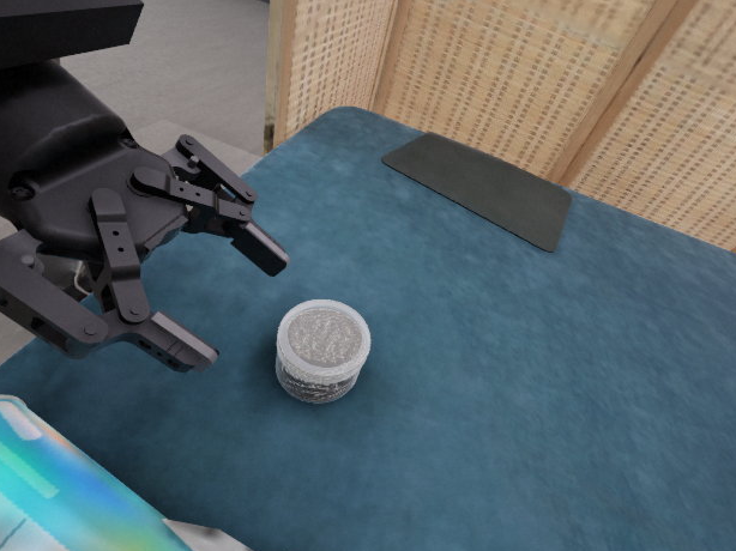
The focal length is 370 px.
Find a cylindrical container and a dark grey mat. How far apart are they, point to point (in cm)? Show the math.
Cylindrical container: pixel (319, 392), depth ≈ 23.1 cm
Dark grey mat: pixel (510, 192), depth ≈ 54.3 cm
Difference across the image ≈ 28.7 cm
Depth difference = 54.3 − 23.1 = 31.2 cm
Straight-line distance = √(difference across the image² + depth difference²) = √(28.7² + 31.2²) = 42.4 cm
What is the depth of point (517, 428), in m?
0.271
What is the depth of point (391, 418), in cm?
25.0
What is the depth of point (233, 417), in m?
0.222
